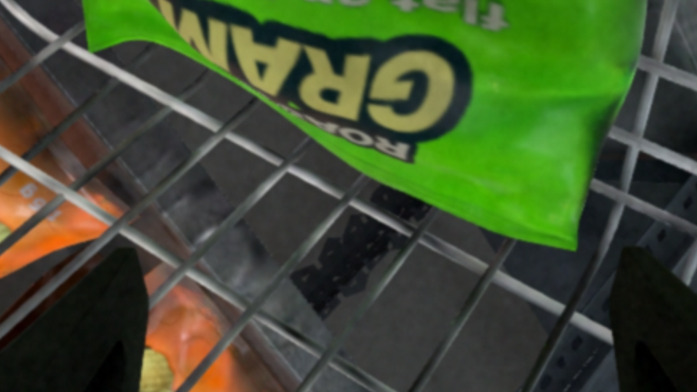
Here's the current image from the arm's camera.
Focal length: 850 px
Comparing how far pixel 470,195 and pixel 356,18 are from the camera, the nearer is pixel 356,18.
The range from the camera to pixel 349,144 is 0.228 m.
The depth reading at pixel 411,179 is 0.230 m.
